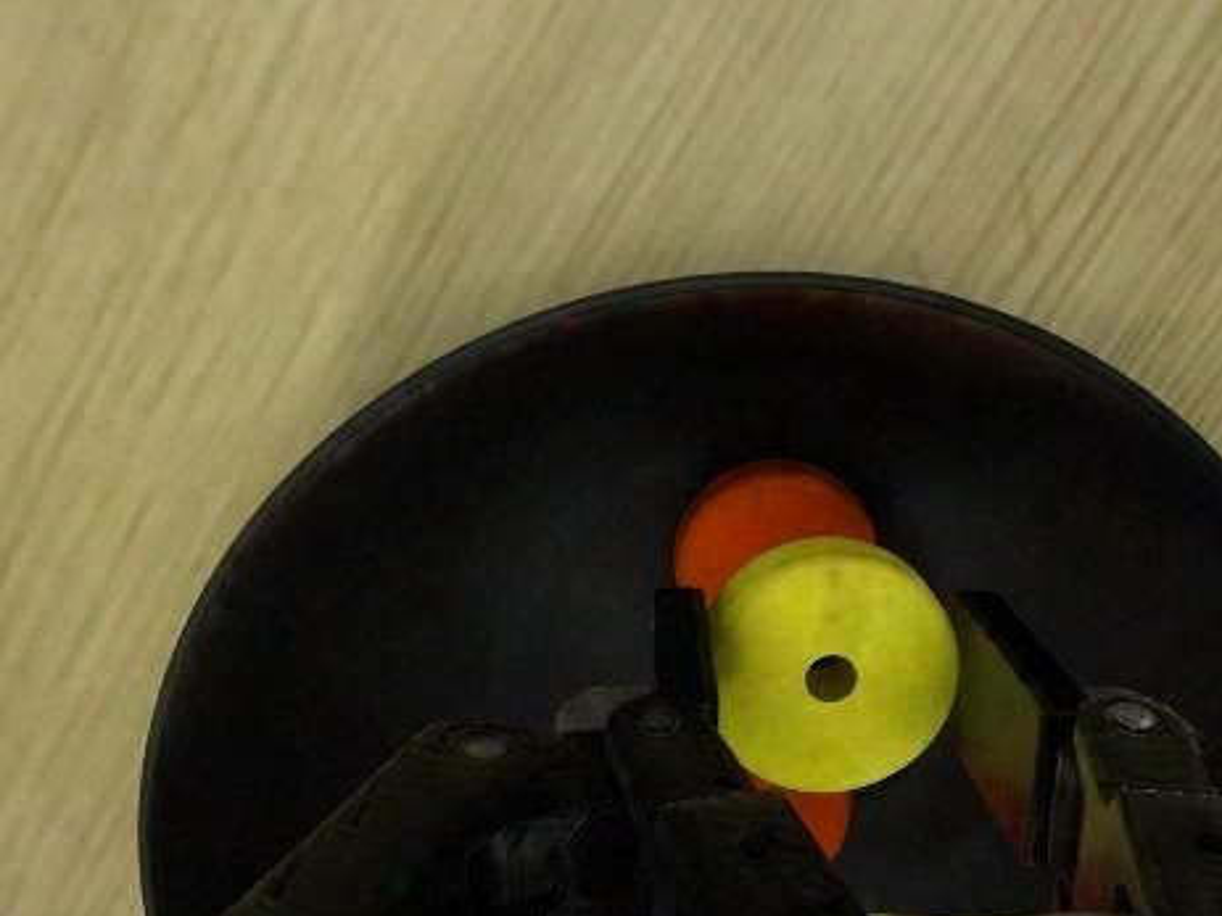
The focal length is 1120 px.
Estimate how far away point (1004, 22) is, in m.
0.193
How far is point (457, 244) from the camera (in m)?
0.198
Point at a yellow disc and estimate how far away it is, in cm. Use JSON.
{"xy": [771, 671], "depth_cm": 15.8}
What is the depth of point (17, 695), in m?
0.215
